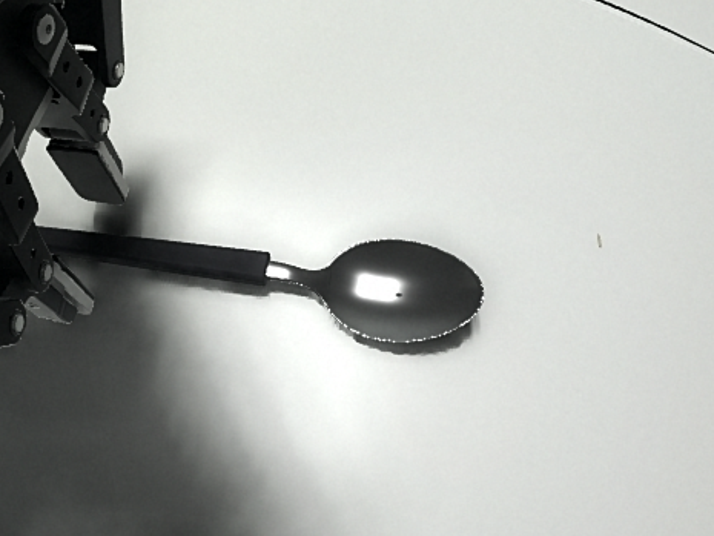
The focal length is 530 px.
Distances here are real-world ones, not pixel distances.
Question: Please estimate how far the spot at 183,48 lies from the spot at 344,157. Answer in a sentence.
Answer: The distance of the spot at 183,48 from the spot at 344,157 is about 105 mm.

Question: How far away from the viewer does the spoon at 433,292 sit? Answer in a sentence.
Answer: The spoon at 433,292 sits 198 mm from the camera.

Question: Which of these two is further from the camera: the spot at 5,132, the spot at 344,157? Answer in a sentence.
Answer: Comparing how far the spot at 5,132 and the spot at 344,157 are from the camera, the farther is the spot at 344,157.

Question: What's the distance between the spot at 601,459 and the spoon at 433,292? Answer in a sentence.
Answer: The Euclidean distance from the spot at 601,459 to the spoon at 433,292 measures 96 mm.

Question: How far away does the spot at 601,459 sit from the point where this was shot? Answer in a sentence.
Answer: In this image, the depth of the spot at 601,459 is roughly 185 mm.

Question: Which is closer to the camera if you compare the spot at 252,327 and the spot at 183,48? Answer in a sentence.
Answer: In this photo, of the spot at 252,327 and the spot at 183,48, the one closer to the camera is the spot at 252,327.

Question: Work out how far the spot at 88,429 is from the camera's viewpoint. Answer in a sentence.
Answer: The range from the camera to the spot at 88,429 is 175 mm.

